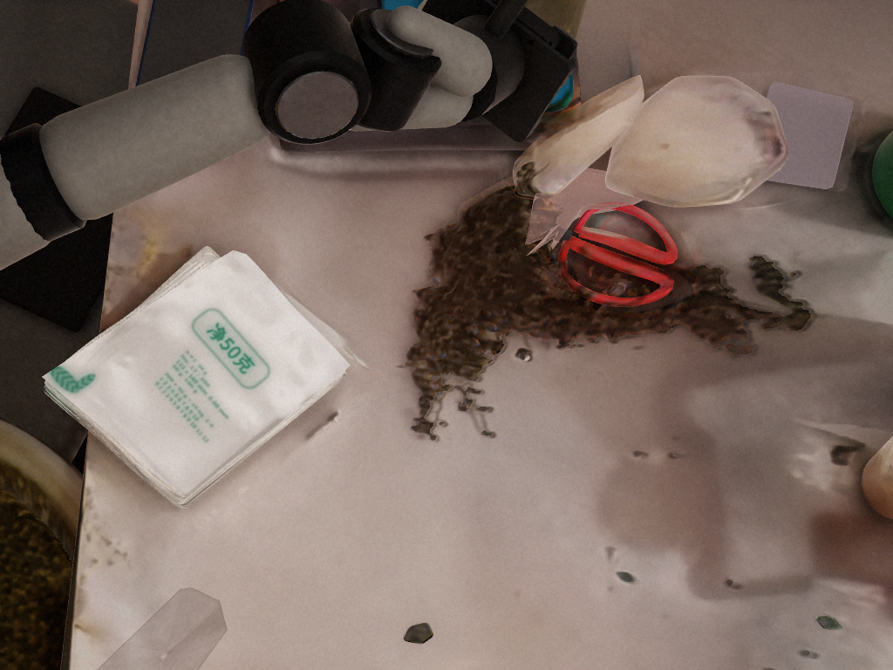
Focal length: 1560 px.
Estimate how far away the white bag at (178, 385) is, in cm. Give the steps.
Real size ≈ 15.4 cm
Opposite edges: (114, 437), (287, 300)
Apparent size = √((287 − 114)² + (437 − 300)²) = 221 px
Distance = focal length × real size ÷ apparent size = 1560 × 15.4 ÷ 221 = 108.7 cm
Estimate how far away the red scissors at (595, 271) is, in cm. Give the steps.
Real size ≈ 8.2 cm
Opposite edges: (559, 256), (659, 299)
Apparent size = √((659 − 559)² + (299 − 256)²) = 109 px
Distance = focal length × real size ÷ apparent size = 1560 × 8.2 ÷ 109 = 117.4 cm
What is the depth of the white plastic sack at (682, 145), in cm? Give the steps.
Real size ≈ 9.7 cm
Opposite edges: (668, 82), (696, 206)
Apparent size = √((696 − 668)² + (206 − 82)²) = 127 px
Distance = focal length × real size ÷ apparent size = 1560 × 9.7 ÷ 127 = 119.1 cm
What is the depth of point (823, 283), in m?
1.213
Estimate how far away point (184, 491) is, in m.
1.056
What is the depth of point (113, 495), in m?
1.094
